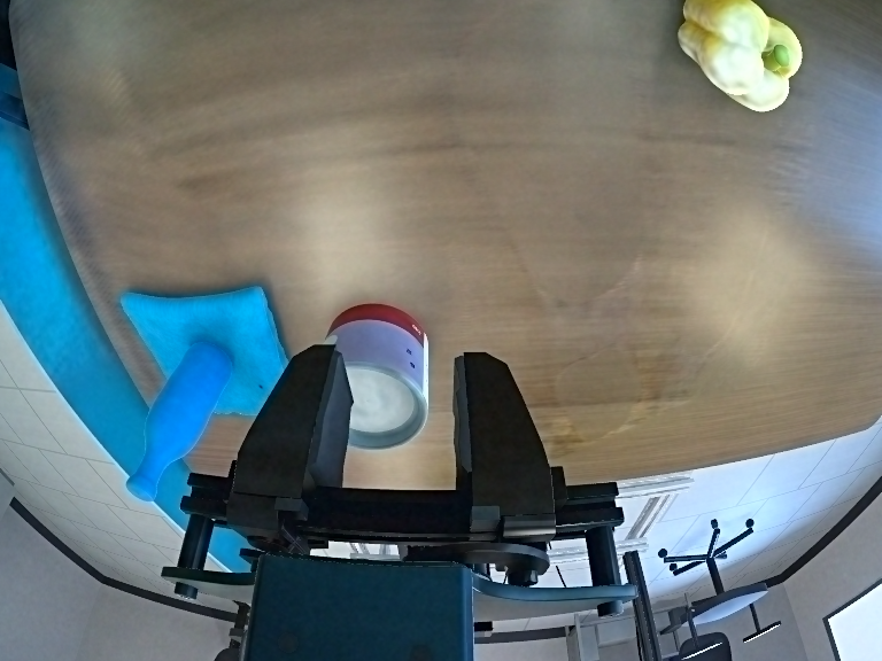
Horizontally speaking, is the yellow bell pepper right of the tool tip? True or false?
true
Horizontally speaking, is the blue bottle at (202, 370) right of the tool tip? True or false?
false
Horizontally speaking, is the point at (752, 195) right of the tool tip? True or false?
true
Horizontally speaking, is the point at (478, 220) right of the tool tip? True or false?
true
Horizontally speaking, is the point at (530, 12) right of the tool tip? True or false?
true
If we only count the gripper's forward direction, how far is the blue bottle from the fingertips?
71 mm
